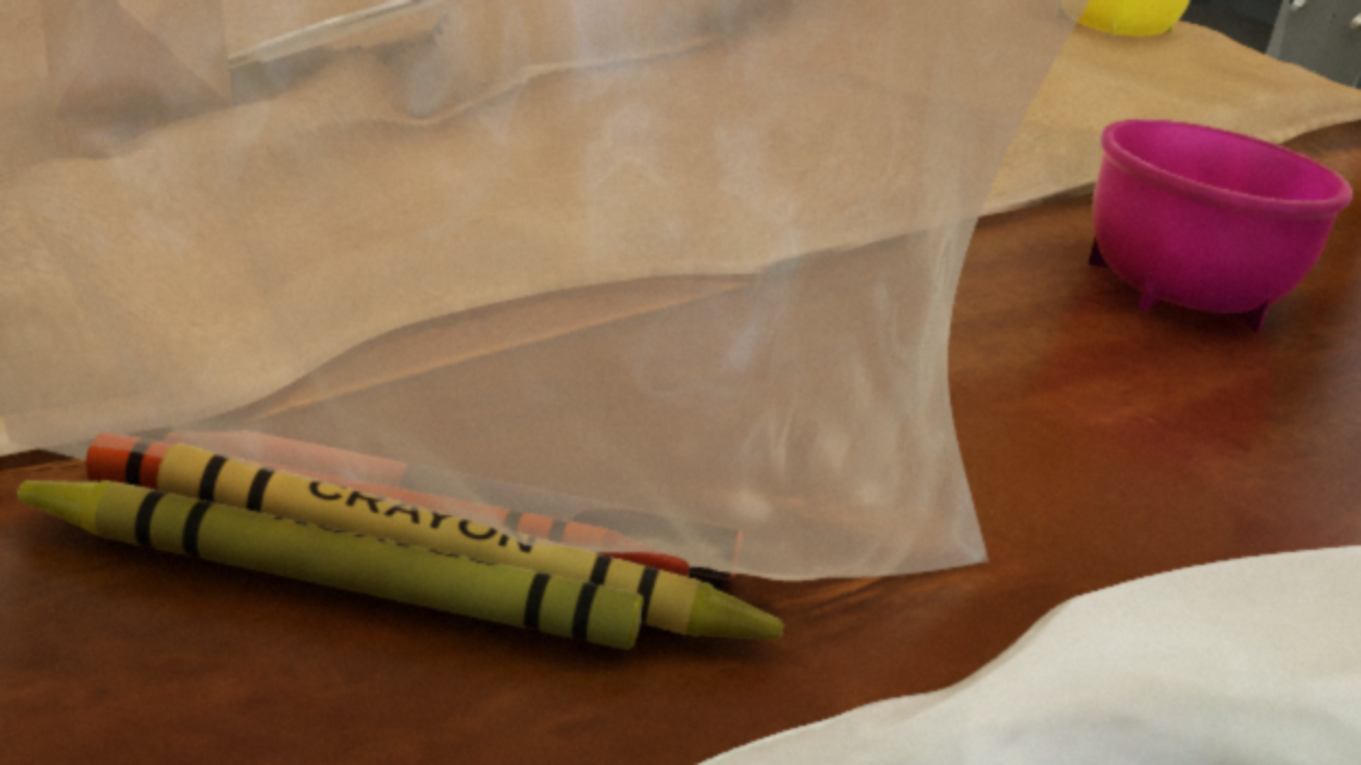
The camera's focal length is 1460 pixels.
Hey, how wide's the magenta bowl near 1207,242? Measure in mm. 53 mm
